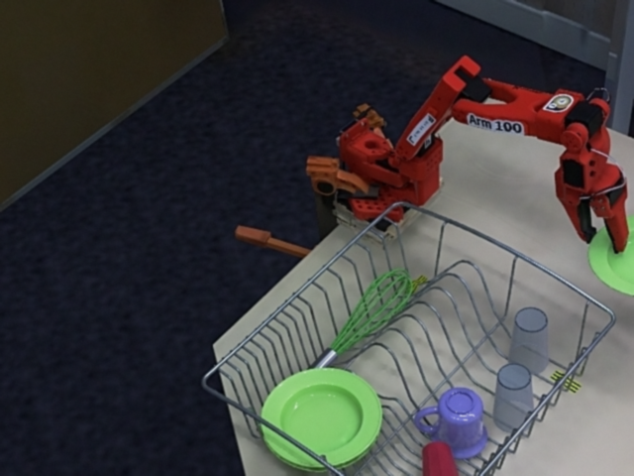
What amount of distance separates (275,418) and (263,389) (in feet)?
0.34

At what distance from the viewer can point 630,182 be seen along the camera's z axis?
1602 millimetres

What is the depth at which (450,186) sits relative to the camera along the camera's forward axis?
5.310 ft

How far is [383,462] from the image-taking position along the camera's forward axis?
1.33 metres

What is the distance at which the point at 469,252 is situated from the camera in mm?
1535

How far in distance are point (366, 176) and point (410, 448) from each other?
1.195 ft

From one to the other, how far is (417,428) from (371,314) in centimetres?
19.3

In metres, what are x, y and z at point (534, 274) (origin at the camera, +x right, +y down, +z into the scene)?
(0.261, 0.043, 1.503)

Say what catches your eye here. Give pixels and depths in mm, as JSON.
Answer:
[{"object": "metal dish rack", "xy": [517, 431], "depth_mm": 1230}, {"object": "whisk", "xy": [328, 358], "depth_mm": 1388}, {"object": "clear grey cup", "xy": [536, 324], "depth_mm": 1354}, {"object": "purple mug", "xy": [472, 436], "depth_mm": 1304}]

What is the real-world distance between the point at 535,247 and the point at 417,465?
1.150 ft

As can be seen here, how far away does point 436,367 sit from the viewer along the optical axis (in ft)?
4.64

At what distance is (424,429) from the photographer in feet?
4.34

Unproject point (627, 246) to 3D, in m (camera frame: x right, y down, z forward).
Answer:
(0.342, 0.009, 1.378)

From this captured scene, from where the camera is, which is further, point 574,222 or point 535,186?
point 535,186

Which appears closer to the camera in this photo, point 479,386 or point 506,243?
point 479,386

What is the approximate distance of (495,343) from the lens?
143.2 cm

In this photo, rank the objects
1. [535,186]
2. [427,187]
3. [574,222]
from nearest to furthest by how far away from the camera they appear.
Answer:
[574,222], [427,187], [535,186]

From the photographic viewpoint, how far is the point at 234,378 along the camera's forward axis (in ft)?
4.66
